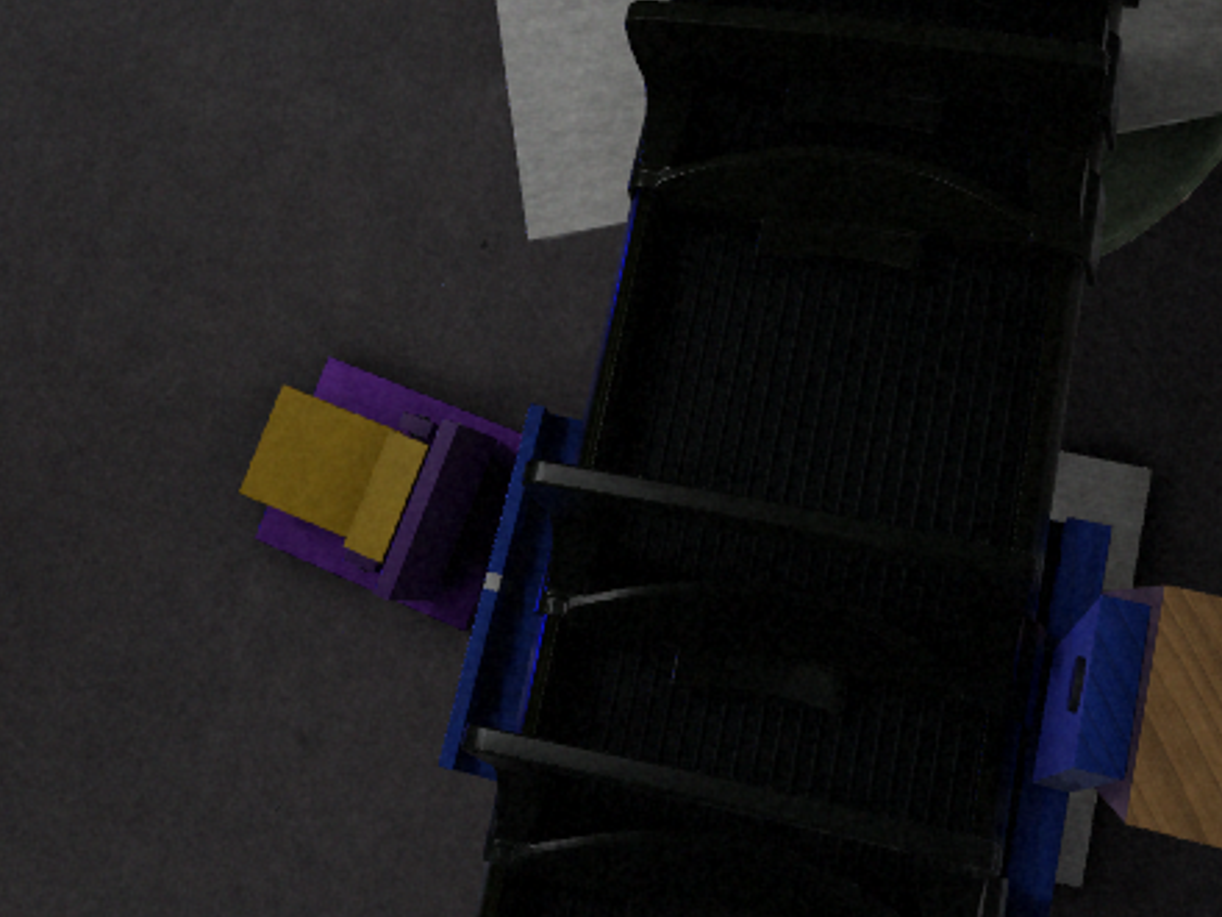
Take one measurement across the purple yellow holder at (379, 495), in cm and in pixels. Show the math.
True size ~ 7.0 cm
Opposite edges: (347, 577), (421, 391)
Size in the image = sqrt((421 - 347)**2 + (577 - 391)**2) = 200 px
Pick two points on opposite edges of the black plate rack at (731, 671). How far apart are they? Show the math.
True size ~ 10.9 cm
Opposite edges: (580, 431), (1052, 502)
Size in the image = sqrt((1052 - 580)**2 + (502 - 431)**2) = 477 px
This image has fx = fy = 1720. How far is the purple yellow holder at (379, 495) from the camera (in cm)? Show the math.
Depth = focal length * true size / size in the image = 1720 * 7.0 / 200 = 60.2 cm
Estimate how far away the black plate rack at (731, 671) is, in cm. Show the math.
Depth = focal length * true size / size in the image = 1720 * 10.9 / 477 = 39.3 cm
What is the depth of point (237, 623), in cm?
61.6
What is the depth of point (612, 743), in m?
0.402
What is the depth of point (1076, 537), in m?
0.394
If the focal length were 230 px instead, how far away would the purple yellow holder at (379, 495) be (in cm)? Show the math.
Depth = focal length * true size / size in the image = 230 * 7.0 / 200 = 8.1 cm
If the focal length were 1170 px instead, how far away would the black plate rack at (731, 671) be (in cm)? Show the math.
Depth = focal length * true size / size in the image = 1170 * 10.9 / 477 = 26.7 cm
